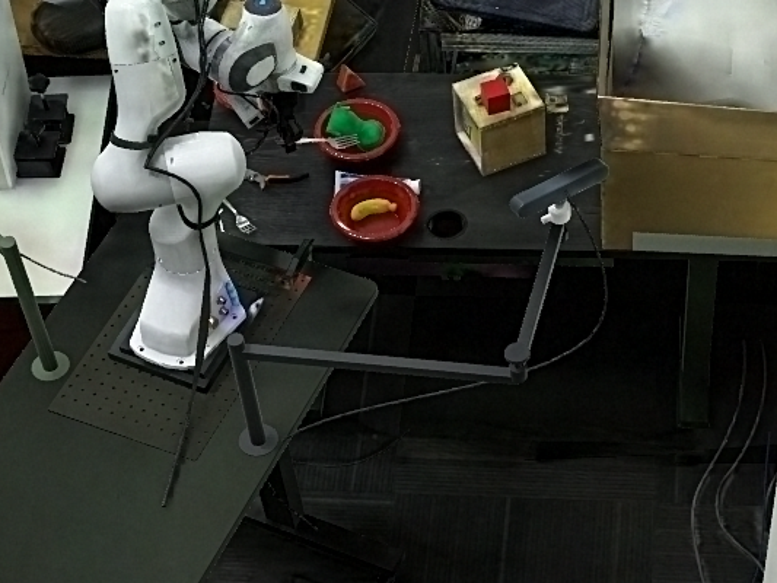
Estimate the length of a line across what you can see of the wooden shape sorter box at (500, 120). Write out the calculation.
Real size ≈ 19.5 cm
Opposite edges: (484, 73), (516, 164)
Size in pixels = √((516 - 484)² + (164 - 73)²) = 96 px
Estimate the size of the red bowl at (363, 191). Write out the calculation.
Real size ≈ 17.4 cm
Opposite edges: (330, 208), (418, 208)
Size in pixels = 418 - 330 = 88 px
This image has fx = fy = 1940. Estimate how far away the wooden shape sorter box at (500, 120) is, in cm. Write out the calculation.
Depth = focal length · real size / size in pixels = 1940 · 19.5 / 96 = 394.1 cm
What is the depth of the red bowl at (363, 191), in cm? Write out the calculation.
Depth = focal length · real size / size in pixels = 1940 · 17.4 / 88 = 383.6 cm
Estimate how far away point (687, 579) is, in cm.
422.0
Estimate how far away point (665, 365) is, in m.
4.570
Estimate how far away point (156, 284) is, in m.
3.384
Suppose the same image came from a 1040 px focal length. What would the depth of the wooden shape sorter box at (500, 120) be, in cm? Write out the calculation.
Depth = focal length · real size / size in pixels = 1040 · 19.5 / 96 = 211.2 cm
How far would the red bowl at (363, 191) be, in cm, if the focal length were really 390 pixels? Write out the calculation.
Depth = focal length · real size / size in pixels = 390 · 17.4 / 88 = 77.1 cm
